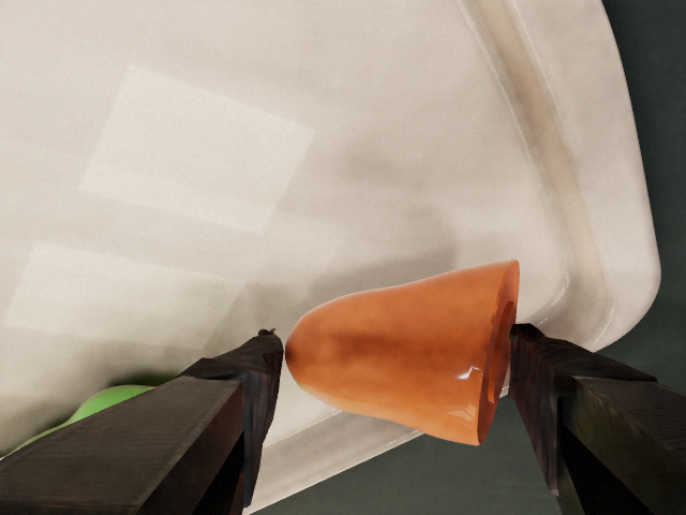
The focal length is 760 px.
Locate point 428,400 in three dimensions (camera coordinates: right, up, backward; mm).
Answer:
(14, -24, -127)

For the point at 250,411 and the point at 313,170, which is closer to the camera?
the point at 250,411

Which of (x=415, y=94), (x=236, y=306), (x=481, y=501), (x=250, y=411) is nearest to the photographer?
(x=250, y=411)

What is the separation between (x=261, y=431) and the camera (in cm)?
12.8

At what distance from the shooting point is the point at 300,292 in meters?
0.168

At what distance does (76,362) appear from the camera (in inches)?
6.77

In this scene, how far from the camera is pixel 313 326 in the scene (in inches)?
5.34

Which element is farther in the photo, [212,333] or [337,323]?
[212,333]

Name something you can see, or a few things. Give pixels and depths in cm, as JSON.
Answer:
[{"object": "orange carrot", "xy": [420, 352], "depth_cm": 12.7}]

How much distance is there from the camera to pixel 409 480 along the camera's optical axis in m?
0.222

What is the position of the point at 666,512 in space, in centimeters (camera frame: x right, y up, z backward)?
(3.8, -3.0, -8.9)

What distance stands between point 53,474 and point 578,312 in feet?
0.429

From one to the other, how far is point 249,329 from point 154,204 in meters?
0.039

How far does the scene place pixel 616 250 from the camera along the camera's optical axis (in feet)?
0.528

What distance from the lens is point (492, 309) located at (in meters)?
0.126

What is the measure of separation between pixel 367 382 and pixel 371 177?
0.043 meters

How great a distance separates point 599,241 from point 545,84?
4.1cm

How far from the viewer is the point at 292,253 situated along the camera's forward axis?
0.530ft
